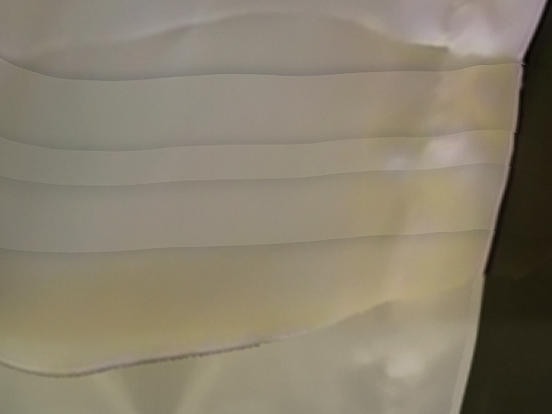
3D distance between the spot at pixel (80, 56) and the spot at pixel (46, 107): 3.6 cm
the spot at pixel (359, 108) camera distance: 89.5 cm
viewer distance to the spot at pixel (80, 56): 86.8 cm
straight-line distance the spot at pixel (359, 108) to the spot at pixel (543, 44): 10.1 cm
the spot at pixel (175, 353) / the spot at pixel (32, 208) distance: 12.3 cm
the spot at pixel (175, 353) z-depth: 96.4 cm
